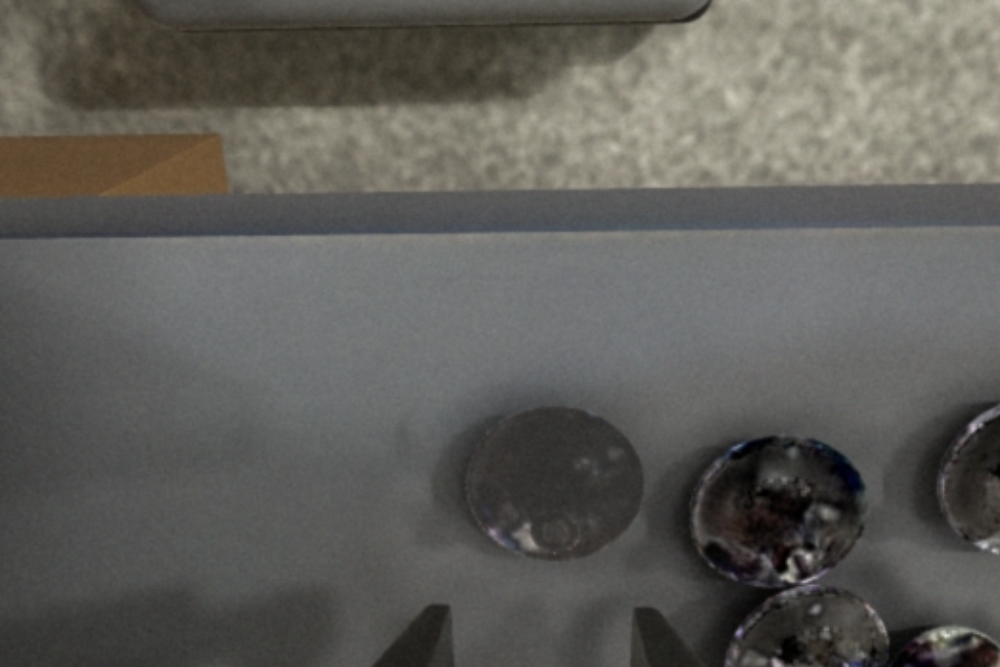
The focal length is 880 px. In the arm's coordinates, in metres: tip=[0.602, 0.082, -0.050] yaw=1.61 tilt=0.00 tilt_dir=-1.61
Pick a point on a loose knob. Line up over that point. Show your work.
Loose knob: pixel (546, 453)
Going straight down, the gripper lands at: (544, 525)
Offset right in the image ≈ 0.000 m
Offset up in the image ≈ 0.007 m
Image right, in the arm's axes = (cos(yaw), sin(yaw)) = (cos(1.61), sin(1.61)) = (-0.039, 0.999)
Image up, in the arm's axes = (-sin(yaw), cos(yaw)) = (-0.999, -0.039)
Move = offset right * image right + offset up * image up = 0.000 * (-0.039, 0.999) + 0.007 * (-0.999, -0.039) = (-0.007, 0.000) m
Target = tip + move = (0.602, 0.082) + (-0.007, 0.000) = (0.595, 0.082) m
Distance to move = sqrt((-0.007)^2 + 0.000^2) = 0.007 m
Lined up already (within 0.02 m)? 0.007 < 0.02, so yes
